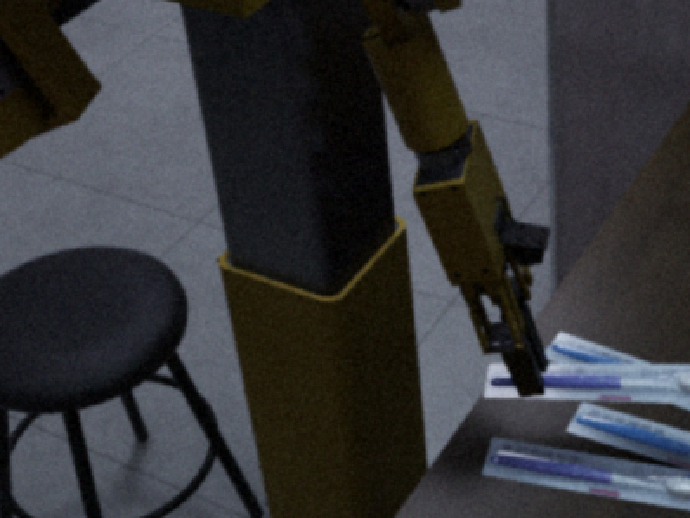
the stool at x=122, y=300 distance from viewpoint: 1.87 m.
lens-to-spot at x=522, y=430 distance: 1.23 m.
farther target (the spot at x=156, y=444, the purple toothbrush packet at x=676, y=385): The spot at x=156, y=444.
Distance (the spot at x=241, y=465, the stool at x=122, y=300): 0.49 m.
